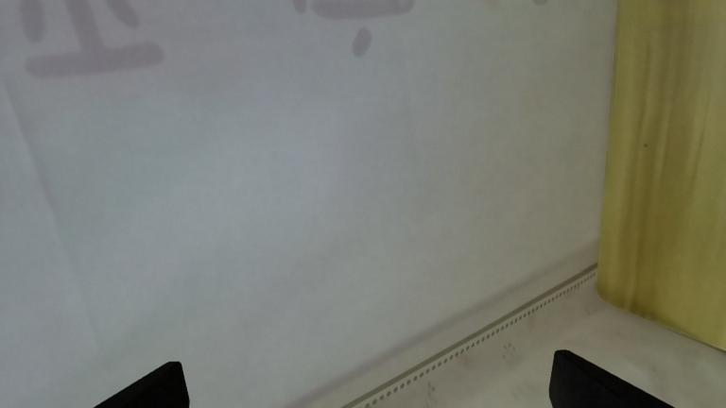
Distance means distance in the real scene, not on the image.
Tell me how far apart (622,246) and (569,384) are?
72.5 centimetres

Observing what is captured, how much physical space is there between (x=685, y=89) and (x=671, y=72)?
0.093 feet

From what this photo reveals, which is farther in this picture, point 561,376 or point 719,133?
point 719,133

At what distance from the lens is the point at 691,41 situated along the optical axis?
0.57 meters

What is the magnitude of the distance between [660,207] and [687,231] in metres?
0.05

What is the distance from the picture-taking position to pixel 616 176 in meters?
0.70

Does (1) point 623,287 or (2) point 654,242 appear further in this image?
(1) point 623,287

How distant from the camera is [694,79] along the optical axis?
1.906ft

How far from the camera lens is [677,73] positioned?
0.59m

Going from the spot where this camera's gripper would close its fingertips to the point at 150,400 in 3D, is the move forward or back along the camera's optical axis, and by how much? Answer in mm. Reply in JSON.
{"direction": "back", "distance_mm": 18}

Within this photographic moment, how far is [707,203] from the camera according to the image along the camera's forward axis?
0.61m

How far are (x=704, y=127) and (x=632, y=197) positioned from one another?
0.14 meters

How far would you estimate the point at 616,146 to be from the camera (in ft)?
2.25

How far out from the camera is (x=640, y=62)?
0.62 m

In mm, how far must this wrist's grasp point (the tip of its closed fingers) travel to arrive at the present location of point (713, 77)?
655

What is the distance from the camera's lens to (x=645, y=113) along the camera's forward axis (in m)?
0.64

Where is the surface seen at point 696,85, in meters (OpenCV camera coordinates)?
(0.423, -0.151, 0.581)

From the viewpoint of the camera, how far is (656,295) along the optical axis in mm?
706

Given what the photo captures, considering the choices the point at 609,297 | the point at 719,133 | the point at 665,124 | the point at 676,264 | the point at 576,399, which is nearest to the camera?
the point at 576,399

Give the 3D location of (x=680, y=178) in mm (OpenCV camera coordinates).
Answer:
(436, -34, 629)

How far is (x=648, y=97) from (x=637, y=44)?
73mm

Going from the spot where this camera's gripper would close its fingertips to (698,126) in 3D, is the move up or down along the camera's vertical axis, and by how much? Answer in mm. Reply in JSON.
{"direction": "up", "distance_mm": 143}

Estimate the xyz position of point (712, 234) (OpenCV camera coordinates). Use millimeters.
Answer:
(472, 41, 618)

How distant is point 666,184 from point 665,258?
0.11 meters

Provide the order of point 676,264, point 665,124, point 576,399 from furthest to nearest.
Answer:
point 676,264, point 665,124, point 576,399

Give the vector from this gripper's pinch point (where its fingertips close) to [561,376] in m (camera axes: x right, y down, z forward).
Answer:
(0.045, -0.002, -0.006)

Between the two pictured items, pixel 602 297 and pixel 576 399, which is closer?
pixel 576 399
